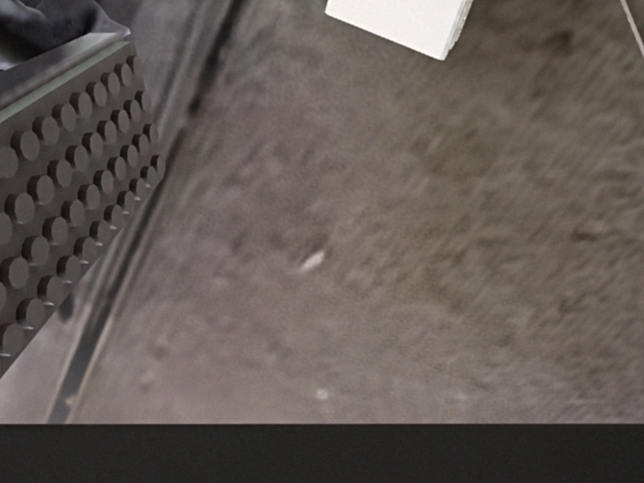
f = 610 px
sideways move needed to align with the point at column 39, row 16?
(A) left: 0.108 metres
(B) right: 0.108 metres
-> (A)
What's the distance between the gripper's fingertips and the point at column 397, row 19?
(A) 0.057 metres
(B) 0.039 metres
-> (A)
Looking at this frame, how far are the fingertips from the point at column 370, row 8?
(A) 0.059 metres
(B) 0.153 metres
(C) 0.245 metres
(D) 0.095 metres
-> (A)
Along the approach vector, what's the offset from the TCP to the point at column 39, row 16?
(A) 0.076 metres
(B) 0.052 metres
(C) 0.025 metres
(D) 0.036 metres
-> (A)
